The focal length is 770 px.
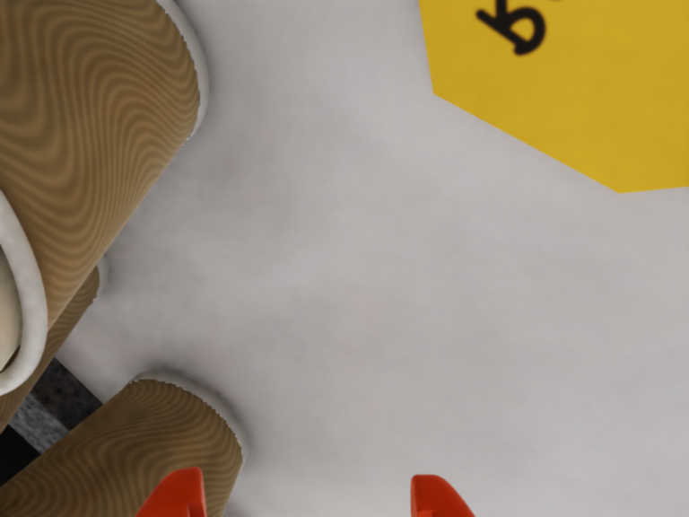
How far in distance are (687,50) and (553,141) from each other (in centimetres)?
3.3

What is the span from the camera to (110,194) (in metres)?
0.160

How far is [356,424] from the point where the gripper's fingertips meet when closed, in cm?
14.3

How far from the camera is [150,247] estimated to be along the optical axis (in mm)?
249

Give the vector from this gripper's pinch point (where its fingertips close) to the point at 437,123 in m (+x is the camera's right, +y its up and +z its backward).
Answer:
(0.028, 0.066, -0.067)

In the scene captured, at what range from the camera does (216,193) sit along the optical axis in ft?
0.739

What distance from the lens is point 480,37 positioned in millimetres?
168

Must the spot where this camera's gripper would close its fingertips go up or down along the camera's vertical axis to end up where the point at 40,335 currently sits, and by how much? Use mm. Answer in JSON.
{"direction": "up", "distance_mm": 20}

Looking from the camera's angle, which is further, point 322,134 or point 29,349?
point 322,134

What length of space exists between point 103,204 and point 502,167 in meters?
0.092

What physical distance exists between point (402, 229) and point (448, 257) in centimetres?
1.4

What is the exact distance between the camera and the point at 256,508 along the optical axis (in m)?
0.312

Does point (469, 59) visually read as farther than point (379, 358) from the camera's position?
No

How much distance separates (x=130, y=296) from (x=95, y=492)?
0.221 feet

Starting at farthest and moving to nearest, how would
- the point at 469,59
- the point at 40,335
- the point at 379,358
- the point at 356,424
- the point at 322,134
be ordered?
the point at 356,424, the point at 379,358, the point at 322,134, the point at 469,59, the point at 40,335

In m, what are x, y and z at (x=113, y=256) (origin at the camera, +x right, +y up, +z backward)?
(-0.077, 0.001, -0.258)

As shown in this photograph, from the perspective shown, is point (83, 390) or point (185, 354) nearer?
point (185, 354)

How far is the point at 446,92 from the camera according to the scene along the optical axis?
0.586ft

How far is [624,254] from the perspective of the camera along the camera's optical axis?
187mm

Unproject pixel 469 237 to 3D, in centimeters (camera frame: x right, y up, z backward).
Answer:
(3.2, 0.5, -20.1)

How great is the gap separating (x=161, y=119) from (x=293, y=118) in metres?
0.037

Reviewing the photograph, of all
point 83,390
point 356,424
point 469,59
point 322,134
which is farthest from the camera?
point 83,390

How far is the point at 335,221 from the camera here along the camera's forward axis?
21.5 cm

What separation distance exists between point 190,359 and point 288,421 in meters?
0.041

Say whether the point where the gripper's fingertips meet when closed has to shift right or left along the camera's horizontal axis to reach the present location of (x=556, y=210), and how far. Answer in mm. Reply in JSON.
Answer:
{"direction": "right", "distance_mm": 57}

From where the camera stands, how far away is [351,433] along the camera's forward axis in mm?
264

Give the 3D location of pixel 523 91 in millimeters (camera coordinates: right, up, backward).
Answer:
(40, 37, -172)
